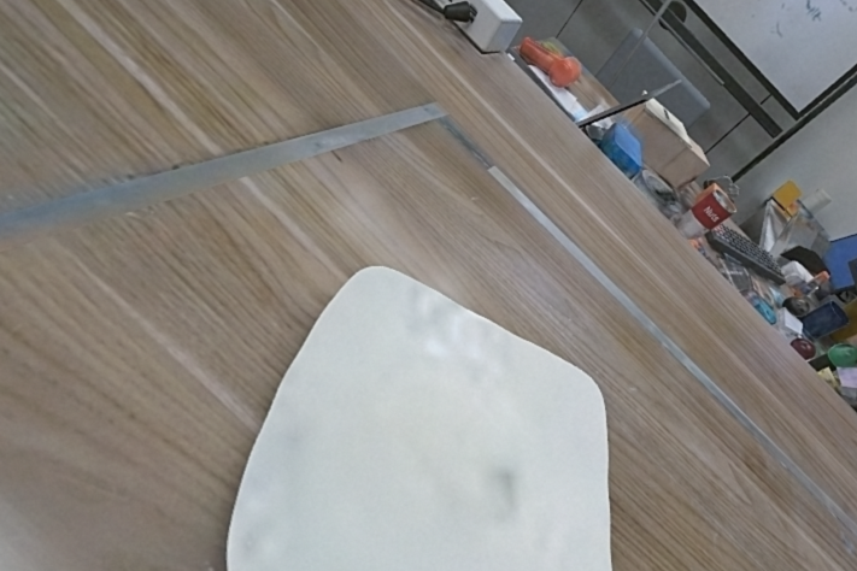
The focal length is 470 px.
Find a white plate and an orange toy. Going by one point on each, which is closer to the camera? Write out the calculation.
White plate: pixel (395, 525), depth ≈ 23.3 cm
Orange toy: pixel (562, 75), depth ≈ 107.4 cm
Compare the depths: 23.3 < 107.4
Answer: white plate
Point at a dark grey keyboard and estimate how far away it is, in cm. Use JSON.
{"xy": [739, 245], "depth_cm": 117.9}
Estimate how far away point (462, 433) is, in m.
0.283
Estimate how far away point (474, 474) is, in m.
0.273
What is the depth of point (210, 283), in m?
0.251
